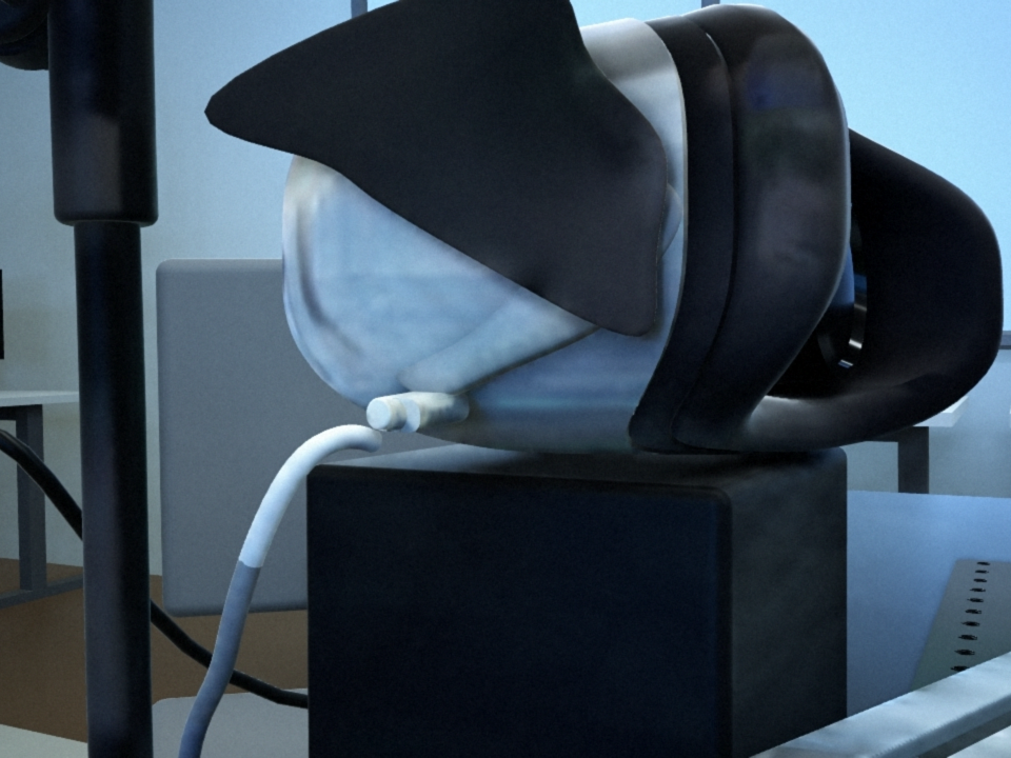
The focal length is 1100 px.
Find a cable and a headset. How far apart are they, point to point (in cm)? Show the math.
Cable: at (239, 597), depth ≈ 18.5 cm
Headset: at (717, 273), depth ≈ 18.2 cm
Offset across the image ≈ 9.6 cm
Depth offset = 18.5 - 18.2 = 0.3 cm
Straight-line distance = √(offset across the image² + depth offset²) = √(9.6² + 0.3²) = 9.6 cm
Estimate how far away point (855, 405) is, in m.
0.286
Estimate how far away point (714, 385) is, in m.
0.192
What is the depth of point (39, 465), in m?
0.356
